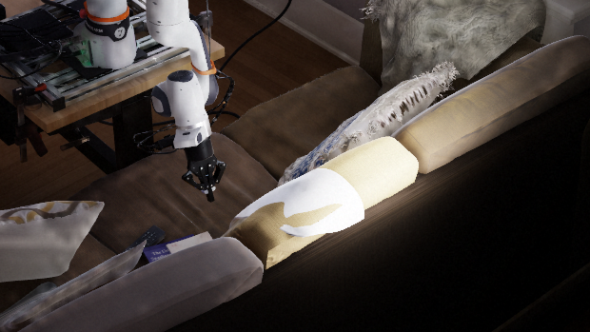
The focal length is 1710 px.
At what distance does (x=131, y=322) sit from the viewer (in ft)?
12.522

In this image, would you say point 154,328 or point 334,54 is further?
point 334,54

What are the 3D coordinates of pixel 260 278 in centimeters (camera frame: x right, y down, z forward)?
(-8.2, 26.5, 404.4)

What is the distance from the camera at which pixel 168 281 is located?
3.913 metres

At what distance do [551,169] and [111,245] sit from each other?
121.7cm

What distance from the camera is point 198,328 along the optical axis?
3.963 m

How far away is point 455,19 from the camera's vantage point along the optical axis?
4966 millimetres

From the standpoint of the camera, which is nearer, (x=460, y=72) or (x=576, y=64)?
(x=576, y=64)

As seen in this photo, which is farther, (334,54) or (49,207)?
(334,54)

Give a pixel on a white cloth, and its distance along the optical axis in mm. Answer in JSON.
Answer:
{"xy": [314, 192], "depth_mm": 4170}

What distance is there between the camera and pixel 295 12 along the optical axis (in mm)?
6363

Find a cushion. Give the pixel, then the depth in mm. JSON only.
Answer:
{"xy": [171, 298], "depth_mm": 3885}

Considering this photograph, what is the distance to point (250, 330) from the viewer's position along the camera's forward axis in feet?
13.421

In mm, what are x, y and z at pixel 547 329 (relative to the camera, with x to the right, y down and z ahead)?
(733, 475, 4972)

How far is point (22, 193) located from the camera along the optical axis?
18.409 feet

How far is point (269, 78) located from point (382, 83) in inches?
35.17

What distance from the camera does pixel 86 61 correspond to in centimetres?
482.2

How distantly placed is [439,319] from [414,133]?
0.567 m

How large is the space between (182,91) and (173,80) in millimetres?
38
